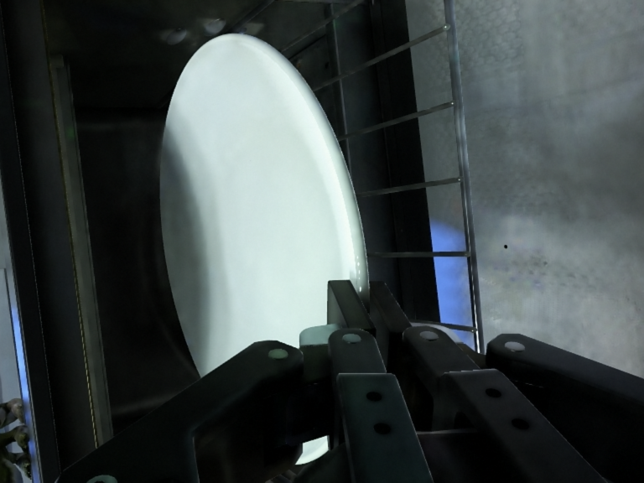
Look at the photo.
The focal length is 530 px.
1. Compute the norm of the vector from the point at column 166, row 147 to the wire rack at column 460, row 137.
approximately 161 mm
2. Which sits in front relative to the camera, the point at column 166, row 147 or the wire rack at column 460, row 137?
the wire rack at column 460, row 137
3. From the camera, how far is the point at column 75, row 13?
approximately 241 mm
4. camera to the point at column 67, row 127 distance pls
approximately 292 mm
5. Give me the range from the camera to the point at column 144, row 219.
approximately 450 mm
